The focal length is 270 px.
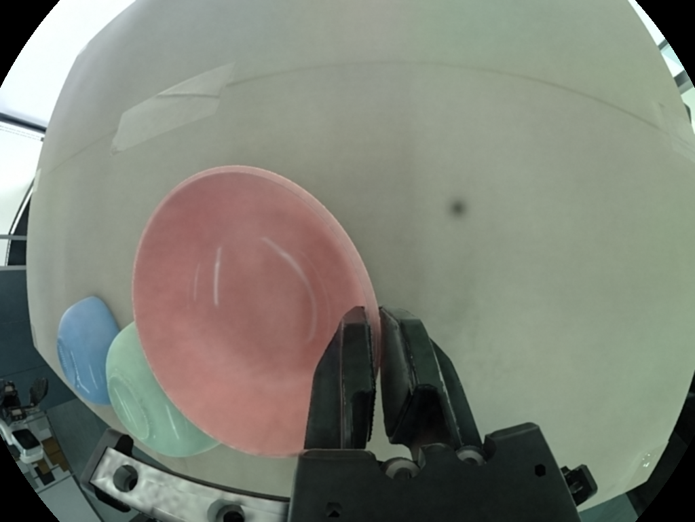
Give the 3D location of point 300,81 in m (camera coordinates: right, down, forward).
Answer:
(-0.034, -0.131, 0.163)

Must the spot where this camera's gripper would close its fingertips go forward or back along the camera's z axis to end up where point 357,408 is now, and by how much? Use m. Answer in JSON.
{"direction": "back", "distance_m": 0.053}

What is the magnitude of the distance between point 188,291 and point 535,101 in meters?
0.266

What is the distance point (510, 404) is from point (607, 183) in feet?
0.563

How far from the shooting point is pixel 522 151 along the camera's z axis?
0.447 ft

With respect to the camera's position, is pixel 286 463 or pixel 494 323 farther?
pixel 286 463

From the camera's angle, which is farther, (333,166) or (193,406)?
(333,166)

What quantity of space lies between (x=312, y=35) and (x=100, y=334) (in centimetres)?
34.0

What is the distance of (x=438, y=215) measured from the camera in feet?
0.485

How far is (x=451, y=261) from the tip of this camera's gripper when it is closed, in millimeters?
68

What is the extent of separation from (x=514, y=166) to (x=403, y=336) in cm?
13.8

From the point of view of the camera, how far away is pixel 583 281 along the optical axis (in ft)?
0.422

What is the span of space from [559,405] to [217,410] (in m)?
0.227

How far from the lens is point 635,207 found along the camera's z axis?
0.116 metres

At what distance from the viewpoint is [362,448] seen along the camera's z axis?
0.064 meters

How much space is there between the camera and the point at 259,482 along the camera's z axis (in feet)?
0.571

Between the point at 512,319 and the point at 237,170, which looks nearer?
the point at 237,170

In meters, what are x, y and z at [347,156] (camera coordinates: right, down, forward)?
(0.000, -0.065, 0.157)

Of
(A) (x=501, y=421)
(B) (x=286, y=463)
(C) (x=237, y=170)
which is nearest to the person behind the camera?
(C) (x=237, y=170)

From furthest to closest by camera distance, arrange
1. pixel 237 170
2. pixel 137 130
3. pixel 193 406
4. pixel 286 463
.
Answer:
pixel 137 130, pixel 286 463, pixel 193 406, pixel 237 170

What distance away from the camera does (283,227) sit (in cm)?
13.6

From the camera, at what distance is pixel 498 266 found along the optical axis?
141mm

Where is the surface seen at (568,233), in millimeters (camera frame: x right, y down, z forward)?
(143, -18, 131)

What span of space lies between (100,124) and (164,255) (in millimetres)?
314

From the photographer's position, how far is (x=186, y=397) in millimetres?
118

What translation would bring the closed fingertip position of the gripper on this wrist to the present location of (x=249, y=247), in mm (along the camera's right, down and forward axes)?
(-65, -29, 40)

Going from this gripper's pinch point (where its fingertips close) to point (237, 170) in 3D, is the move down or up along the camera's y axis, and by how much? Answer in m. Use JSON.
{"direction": "up", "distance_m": 0.056}
